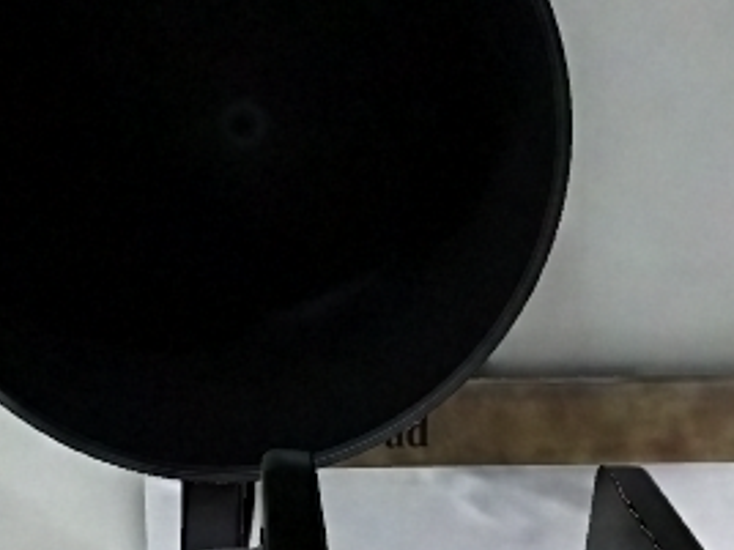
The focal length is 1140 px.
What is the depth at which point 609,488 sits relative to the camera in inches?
6.44

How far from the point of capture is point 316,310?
0.291 meters

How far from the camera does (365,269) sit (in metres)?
0.291

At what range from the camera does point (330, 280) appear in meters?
0.292

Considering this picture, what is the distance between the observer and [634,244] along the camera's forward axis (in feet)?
0.973

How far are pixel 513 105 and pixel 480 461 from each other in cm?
10.3

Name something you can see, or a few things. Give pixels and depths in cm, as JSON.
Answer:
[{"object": "black cup", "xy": [264, 140], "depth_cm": 28.6}]

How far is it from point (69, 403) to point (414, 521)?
0.114m

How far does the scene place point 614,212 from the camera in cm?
29.5

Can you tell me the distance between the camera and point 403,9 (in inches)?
11.04

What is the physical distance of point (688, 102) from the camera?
291 millimetres

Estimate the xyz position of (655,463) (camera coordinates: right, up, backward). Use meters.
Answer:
(0.074, -0.049, -0.301)

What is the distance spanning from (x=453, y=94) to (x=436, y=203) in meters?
0.027

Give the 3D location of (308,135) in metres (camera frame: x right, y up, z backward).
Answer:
(-0.015, 0.035, -0.286)
